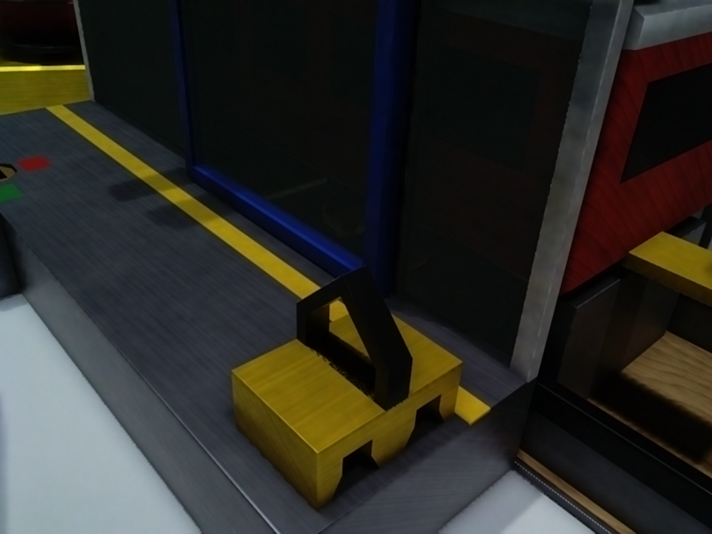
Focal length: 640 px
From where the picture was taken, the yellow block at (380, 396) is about 12.8 cm away.
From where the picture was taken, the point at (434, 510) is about 15.8 cm away.
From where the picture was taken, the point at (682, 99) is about 15.3 cm away.
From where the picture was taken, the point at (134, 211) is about 23.3 cm away.
